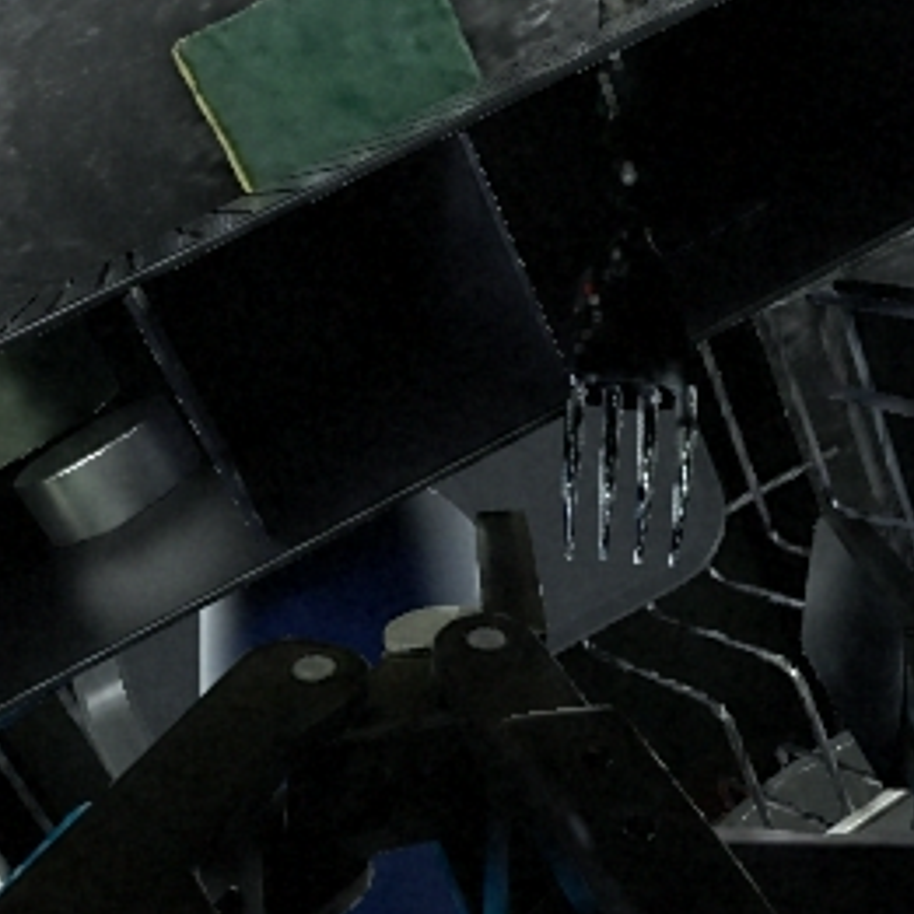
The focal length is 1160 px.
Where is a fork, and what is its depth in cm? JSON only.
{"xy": [632, 330], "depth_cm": 22.5}
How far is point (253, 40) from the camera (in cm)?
33.0
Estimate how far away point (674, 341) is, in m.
0.225
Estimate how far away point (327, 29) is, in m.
0.335
